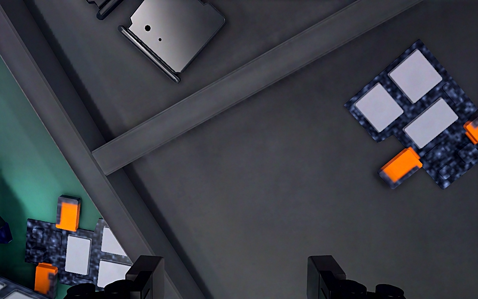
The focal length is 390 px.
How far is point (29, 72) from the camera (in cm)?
18.0
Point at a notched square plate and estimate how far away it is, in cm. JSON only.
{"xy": [171, 18], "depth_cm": 19.1}
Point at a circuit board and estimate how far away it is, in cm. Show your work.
Position in the image: (434, 141)
Edge pixels: (374, 77), (458, 177)
Apparent size = √((458 - 374)² + (177 - 77)²) = 131 px
True size ≈ 7.0 cm
Distance from the camera = focal length · true size / apparent size = 390 · 7.0 / 131 = 20.8 cm
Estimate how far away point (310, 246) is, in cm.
21.7
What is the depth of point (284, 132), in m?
0.20
